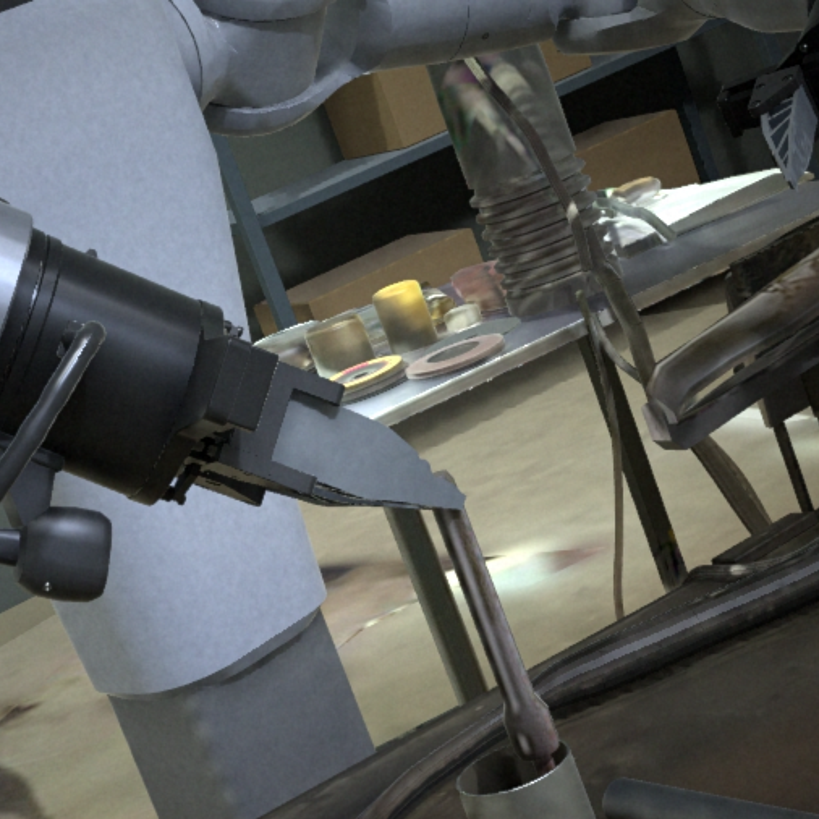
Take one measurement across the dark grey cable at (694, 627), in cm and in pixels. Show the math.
Actual span: about 2.7 cm
Edges: (684, 604), (705, 651)
Apparent span = sqrt((705 - 684)^2 + (651 - 604)^2) = 51 px
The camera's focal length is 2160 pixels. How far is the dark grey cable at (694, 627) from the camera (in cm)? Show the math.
Depth = focal length * actual span / apparent span = 2160 * 2.7 / 51 = 114.4 cm
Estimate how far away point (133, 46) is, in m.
1.277
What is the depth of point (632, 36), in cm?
145.6
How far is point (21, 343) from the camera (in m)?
0.650
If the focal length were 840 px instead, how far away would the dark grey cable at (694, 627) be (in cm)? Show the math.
Depth = focal length * actual span / apparent span = 840 * 2.7 / 51 = 44.5 cm
